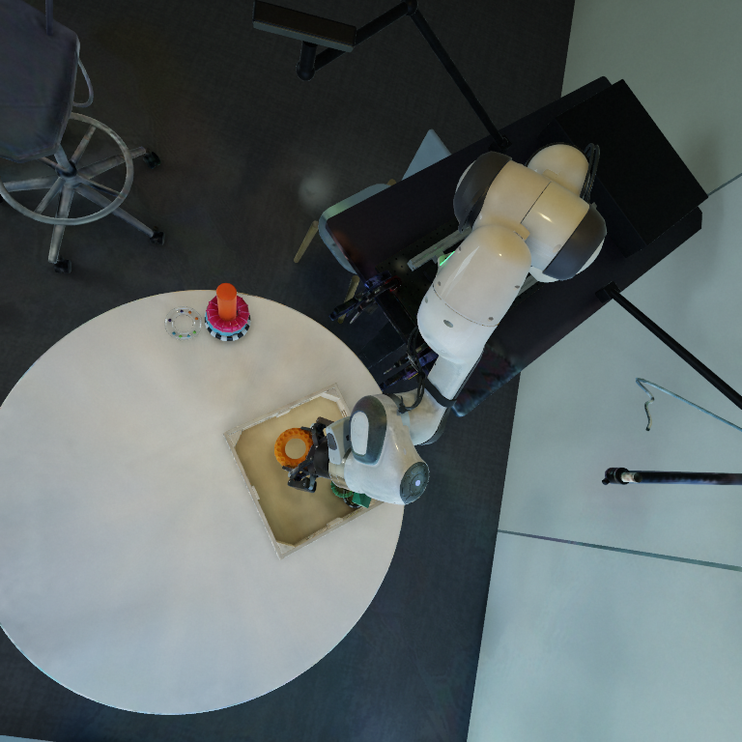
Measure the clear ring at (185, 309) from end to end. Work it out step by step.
True span: about 8.4 cm
Edges: (164, 323), (202, 323)
Span in the image = 202 - 164 = 38 px
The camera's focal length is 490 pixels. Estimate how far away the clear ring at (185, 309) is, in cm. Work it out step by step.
Distance from the camera = focal length * true span / span in the image = 490 * 8.4 / 38 = 108.3 cm
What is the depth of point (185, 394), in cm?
112.8
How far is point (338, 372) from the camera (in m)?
1.235
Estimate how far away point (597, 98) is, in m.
1.547
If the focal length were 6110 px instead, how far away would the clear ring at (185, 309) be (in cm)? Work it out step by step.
Distance from the camera = focal length * true span / span in the image = 6110 * 8.4 / 38 = 1350.6 cm
